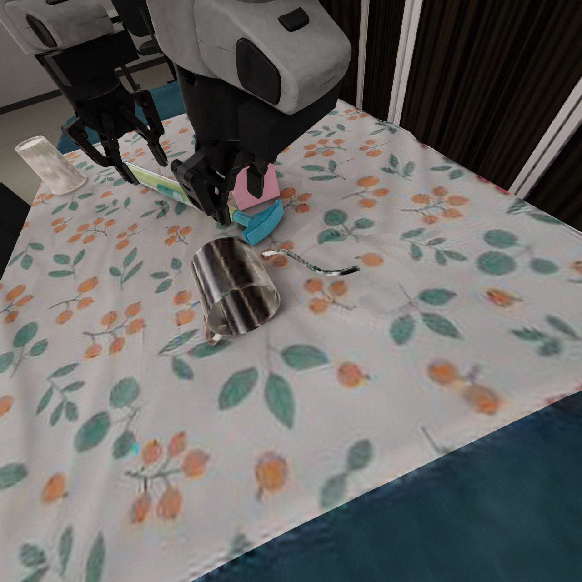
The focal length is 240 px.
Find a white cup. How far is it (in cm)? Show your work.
Location: (59, 183)
Edge pixels: (39, 176), (61, 153)
Span in the image = sqrt((61 - 39)**2 + (176 - 153)**2) = 32 px
True span ~ 6.3 cm
Distance = focal length * true span / span in the image = 240 * 6.3 / 32 = 47.2 cm
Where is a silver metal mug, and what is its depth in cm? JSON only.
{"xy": [235, 282], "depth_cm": 21.0}
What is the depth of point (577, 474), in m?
0.165
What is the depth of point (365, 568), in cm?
15.7
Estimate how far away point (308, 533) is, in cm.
17.0
